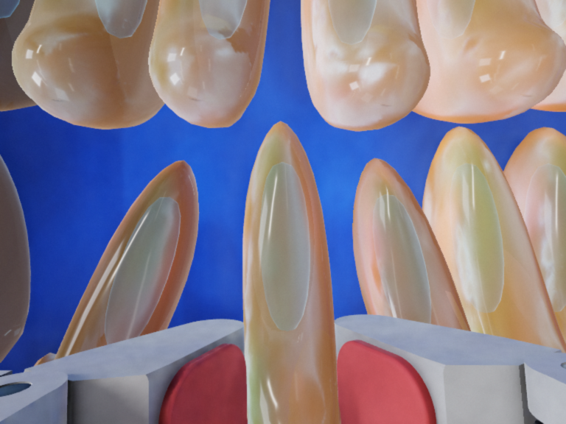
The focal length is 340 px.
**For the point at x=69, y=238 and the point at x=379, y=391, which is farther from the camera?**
The point at x=69, y=238.

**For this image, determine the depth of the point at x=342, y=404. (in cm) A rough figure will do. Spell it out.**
Nine centimetres.

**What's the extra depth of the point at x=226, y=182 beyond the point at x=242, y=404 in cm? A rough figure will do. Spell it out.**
Four centimetres.

